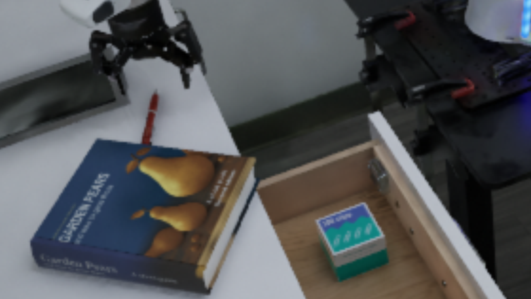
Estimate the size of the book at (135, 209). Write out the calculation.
Actual size ≈ 24.1 cm
Edges: (58, 197), (238, 227)
Size in pixels = √((238 - 58)² + (227 - 197)²) = 182 px
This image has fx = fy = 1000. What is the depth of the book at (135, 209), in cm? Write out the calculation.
Distance = focal length · actual size / size in pixels = 1000 · 24.1 / 182 = 132.4 cm
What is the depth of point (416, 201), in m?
1.340
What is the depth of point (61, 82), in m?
1.614
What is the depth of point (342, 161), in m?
1.435
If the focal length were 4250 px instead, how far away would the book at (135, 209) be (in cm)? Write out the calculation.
Distance = focal length · actual size / size in pixels = 4250 · 24.1 / 182 = 562.8 cm
